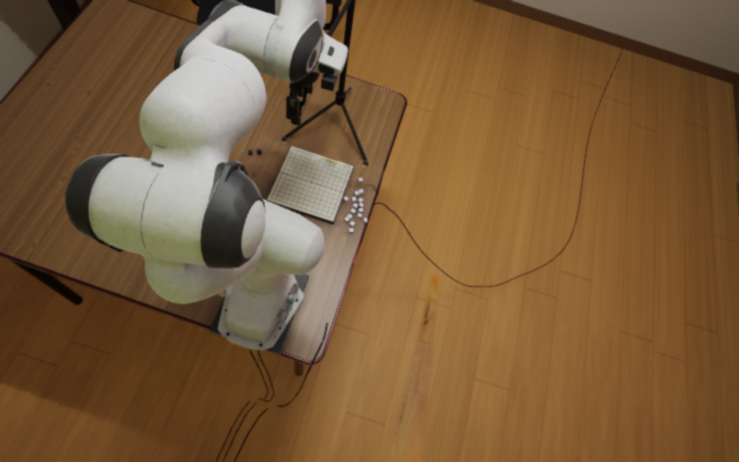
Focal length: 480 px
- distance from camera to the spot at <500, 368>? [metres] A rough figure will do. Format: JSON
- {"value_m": 1.9}
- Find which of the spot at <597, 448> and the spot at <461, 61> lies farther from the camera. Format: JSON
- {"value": "spot at <461, 61>"}
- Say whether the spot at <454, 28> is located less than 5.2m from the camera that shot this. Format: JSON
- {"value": true}
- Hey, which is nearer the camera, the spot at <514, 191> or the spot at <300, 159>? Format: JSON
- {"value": "spot at <300, 159>"}
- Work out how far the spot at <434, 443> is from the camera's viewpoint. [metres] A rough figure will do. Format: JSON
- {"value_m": 1.8}
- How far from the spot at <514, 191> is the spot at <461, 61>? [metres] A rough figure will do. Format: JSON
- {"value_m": 0.8}
